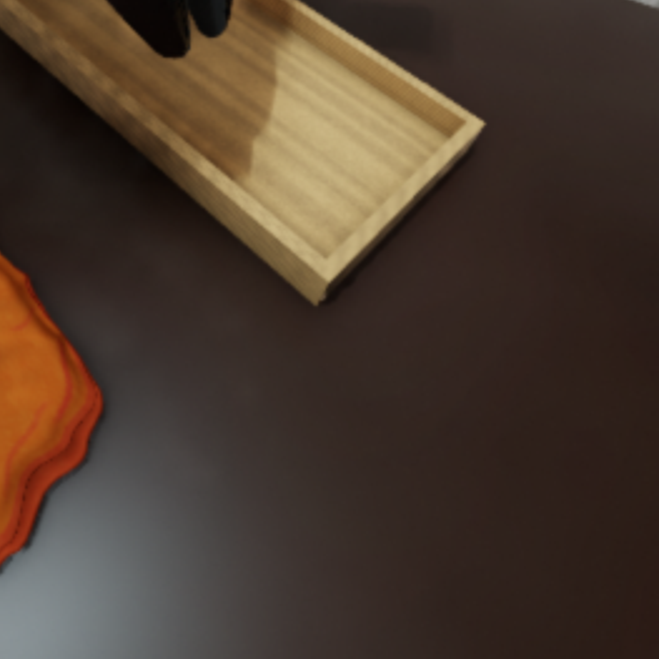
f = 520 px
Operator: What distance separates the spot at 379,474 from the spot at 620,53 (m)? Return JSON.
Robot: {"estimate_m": 0.388}
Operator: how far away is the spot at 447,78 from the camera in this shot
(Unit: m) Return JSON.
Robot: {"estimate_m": 0.341}
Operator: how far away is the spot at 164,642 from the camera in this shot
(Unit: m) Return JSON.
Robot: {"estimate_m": 0.191}
